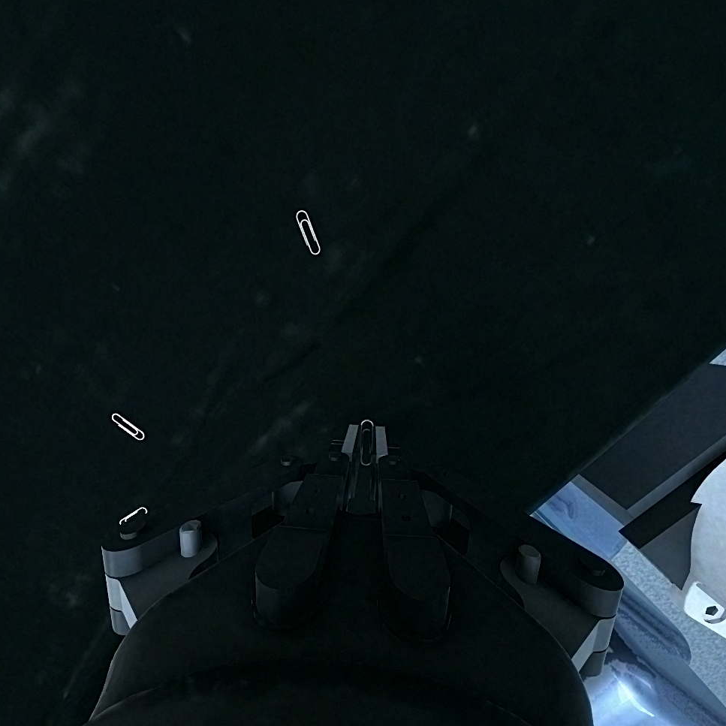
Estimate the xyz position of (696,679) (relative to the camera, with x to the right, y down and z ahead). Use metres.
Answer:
(0.349, 0.339, 0.263)

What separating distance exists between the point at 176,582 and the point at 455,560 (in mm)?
67

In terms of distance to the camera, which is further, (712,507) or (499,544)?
(712,507)

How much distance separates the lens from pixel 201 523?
2.96 inches

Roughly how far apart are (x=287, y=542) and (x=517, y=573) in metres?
0.06

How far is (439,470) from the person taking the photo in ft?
0.33

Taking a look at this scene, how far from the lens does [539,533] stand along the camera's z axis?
7.3cm

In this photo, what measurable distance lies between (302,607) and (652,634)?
0.51m

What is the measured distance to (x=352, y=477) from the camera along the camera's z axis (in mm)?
119

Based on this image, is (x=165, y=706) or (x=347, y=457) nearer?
(x=165, y=706)

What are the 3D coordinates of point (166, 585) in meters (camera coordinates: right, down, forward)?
(-0.046, 0.054, 0.062)

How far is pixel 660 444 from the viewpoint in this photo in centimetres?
21.1

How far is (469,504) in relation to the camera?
3.33 inches

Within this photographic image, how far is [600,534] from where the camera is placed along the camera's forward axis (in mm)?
602

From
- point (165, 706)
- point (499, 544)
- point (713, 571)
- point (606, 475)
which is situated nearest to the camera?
point (165, 706)

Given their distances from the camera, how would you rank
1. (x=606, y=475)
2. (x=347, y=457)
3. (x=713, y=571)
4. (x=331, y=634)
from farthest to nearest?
(x=606, y=475) > (x=713, y=571) > (x=347, y=457) > (x=331, y=634)

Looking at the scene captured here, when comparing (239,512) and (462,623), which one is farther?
(239,512)

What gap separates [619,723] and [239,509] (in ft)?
1.23

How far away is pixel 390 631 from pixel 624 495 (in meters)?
0.26

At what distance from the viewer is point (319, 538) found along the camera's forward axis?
2.32 inches

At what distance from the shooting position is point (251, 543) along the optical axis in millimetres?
67

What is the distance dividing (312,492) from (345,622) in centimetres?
3.4

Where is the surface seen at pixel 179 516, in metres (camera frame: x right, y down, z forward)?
(-0.051, 0.045, 0.074)
